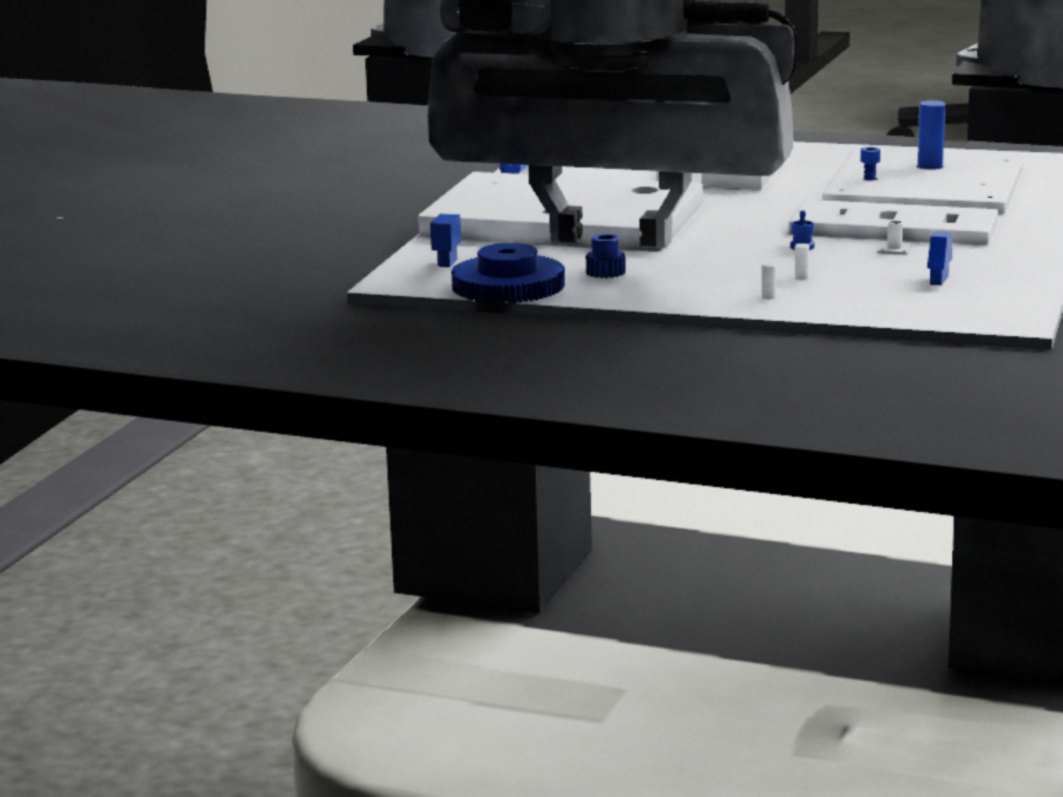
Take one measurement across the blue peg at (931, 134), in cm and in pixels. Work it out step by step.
Actual size ≈ 4.3 cm
Edges: (930, 170), (932, 101)
Size in the image = √((932 − 930)² + (170 − 101)²) = 69 px
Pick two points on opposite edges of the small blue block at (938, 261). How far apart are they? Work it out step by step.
Actual size ≈ 2.9 cm
Edges: (936, 284), (943, 232)
Size in the image = √((943 − 936)² + (284 − 232)²) = 52 px
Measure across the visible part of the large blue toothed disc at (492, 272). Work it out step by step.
Actual size ≈ 6.3 cm
Edges: (451, 272), (564, 272)
Size in the image = 564 − 451 = 113 px
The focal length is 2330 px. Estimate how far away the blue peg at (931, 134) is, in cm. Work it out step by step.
Distance from the camera = focal length × actual size ÷ size in the image = 2330 × 4.3 ÷ 69 = 145.2 cm
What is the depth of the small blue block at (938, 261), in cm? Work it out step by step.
Distance from the camera = focal length × actual size ÷ size in the image = 2330 × 2.9 ÷ 52 = 129.9 cm
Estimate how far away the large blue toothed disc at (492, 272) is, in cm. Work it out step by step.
Distance from the camera = focal length × actual size ÷ size in the image = 2330 × 6.3 ÷ 113 = 129.9 cm
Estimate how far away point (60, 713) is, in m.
2.528
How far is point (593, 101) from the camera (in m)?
1.265
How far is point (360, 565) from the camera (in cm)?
287.5
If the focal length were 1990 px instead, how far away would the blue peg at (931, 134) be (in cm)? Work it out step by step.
Distance from the camera = focal length × actual size ÷ size in the image = 1990 × 4.3 ÷ 69 = 124.0 cm
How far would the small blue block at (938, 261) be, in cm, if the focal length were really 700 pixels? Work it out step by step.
Distance from the camera = focal length × actual size ÷ size in the image = 700 × 2.9 ÷ 52 = 39.0 cm
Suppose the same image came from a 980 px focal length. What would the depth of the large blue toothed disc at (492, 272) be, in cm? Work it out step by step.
Distance from the camera = focal length × actual size ÷ size in the image = 980 × 6.3 ÷ 113 = 54.6 cm
